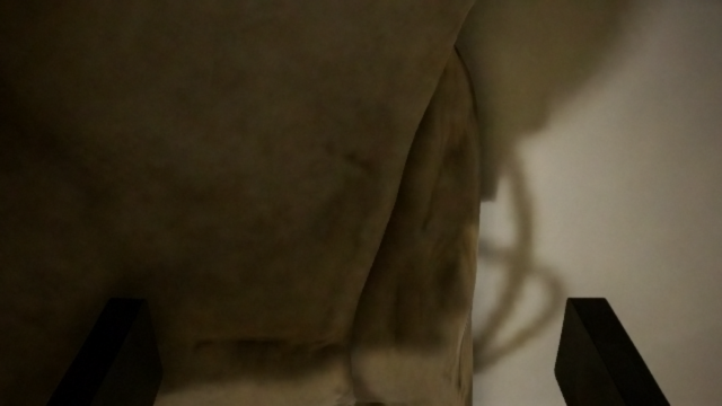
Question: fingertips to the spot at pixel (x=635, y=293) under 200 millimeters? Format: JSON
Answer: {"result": true}

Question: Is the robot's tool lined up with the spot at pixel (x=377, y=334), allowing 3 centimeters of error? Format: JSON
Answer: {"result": true}

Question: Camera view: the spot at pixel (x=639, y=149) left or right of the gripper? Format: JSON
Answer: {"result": "right"}

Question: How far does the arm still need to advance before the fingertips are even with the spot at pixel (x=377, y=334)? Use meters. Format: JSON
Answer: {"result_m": 0.008}

